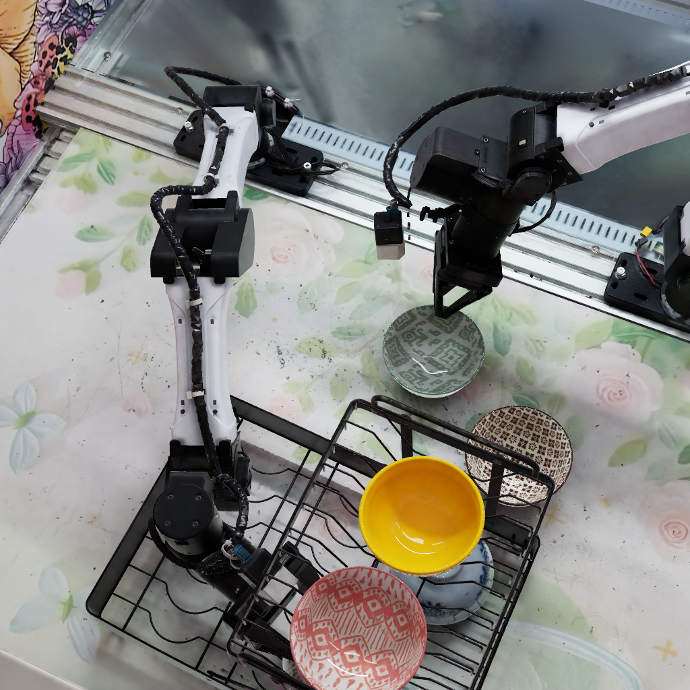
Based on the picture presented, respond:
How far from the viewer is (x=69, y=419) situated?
4.380 ft

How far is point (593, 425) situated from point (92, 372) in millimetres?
607

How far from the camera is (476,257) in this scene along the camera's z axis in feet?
4.010

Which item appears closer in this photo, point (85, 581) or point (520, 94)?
point (520, 94)

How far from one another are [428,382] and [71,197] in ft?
1.809

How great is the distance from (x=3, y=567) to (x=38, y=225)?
0.463 m

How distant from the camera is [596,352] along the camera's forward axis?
1341 mm

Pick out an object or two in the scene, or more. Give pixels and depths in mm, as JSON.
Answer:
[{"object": "black dish rack", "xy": [292, 432], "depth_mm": 1257}, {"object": "grey patterned bowl", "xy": [451, 350], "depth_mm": 1336}, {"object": "yellow bowl", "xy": [432, 500], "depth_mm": 1041}]

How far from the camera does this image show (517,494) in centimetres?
124.7

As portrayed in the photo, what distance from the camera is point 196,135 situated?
150.7 centimetres

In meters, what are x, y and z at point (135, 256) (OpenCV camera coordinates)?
(-0.271, -0.115, 1.439)

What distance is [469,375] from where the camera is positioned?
1287mm

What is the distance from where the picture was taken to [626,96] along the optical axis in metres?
1.047

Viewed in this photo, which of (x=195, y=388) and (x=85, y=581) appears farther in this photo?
(x=85, y=581)

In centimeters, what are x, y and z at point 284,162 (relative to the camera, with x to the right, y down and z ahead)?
(-7.9, -24.0, 146.2)

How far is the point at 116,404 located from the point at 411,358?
1.180ft

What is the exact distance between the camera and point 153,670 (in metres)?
1.191

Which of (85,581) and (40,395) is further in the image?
(40,395)
